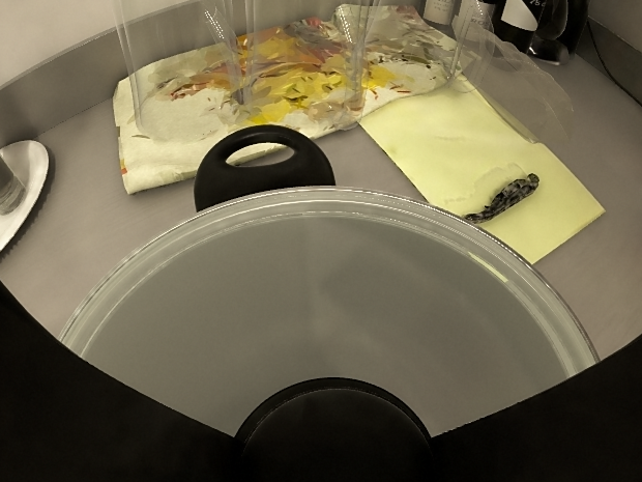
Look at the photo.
Operator: What's the horizontal offset of the mill near (8,189) from the tool tip in this view?
Robot: 35.5 cm to the left
Operator: What's the horizontal offset of the clear cup near (190,59) from the tool tip in this view?
Robot: 11.8 cm to the left
Operator: Distance from the jaw tips to the clear cup near (190,59) along the approach axis?
Robot: 23.9 cm
Operator: Project the fingertip-to-mill near (8,189) vector onto the approach axis: how long is it?
Robot: 24.6 cm
